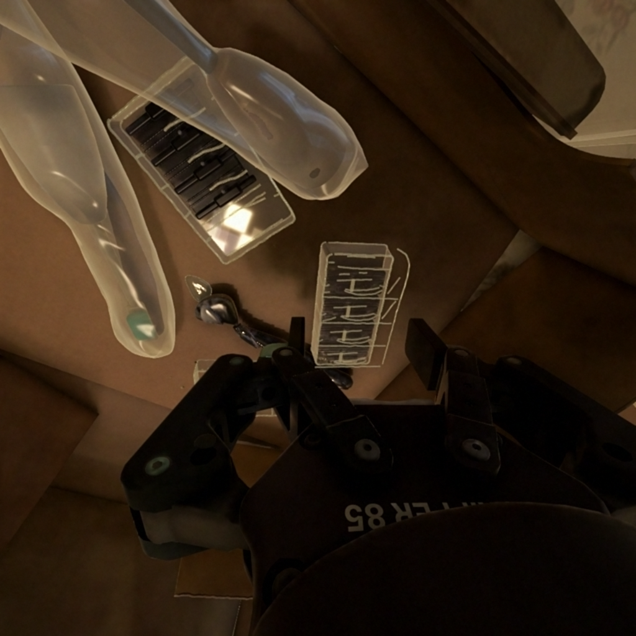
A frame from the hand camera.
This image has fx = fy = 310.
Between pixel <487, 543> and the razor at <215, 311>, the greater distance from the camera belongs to the razor at <215, 311>.
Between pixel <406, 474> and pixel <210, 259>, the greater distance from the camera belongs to pixel <210, 259>.
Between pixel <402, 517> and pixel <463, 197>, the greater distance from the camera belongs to pixel <463, 197>.
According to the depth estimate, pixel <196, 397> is 3.7 inches from the camera.
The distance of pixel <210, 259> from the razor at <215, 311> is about 1.2 inches.
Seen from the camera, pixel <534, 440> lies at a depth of 4.3 inches.
